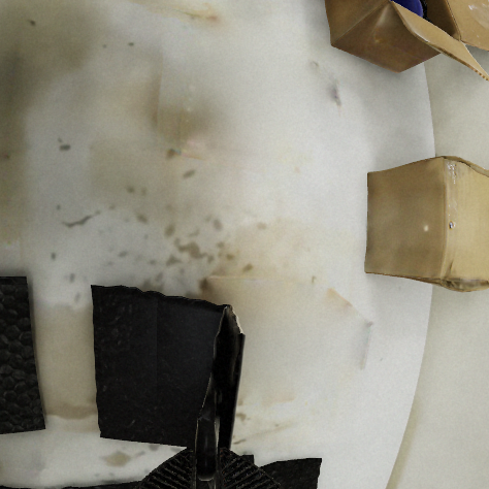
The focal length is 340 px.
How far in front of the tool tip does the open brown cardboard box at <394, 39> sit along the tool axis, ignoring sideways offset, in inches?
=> approximately 5.9 in
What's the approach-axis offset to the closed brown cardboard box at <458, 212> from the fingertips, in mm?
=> approximately 98 mm
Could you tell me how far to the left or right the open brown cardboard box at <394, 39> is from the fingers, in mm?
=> right 211 mm
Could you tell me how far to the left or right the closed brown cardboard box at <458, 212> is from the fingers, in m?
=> right 0.222 m
